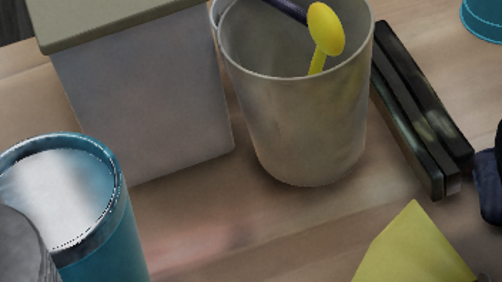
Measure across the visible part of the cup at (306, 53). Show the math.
Actual size ≈ 9.3 cm
Endpoints: (229, 76), (373, 34)
Apparent size = sqrt((373 - 229)^2 + (76 - 34)^2) = 150 px
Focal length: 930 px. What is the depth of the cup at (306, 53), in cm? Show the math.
Distance = focal length * actual size / apparent size = 930 * 9.3 / 150 = 57.7 cm
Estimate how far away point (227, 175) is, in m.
0.666
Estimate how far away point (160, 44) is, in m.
0.596
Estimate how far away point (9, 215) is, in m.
0.384
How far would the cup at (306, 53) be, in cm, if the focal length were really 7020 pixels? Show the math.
Distance = focal length * actual size / apparent size = 7020 * 9.3 / 150 = 435.2 cm
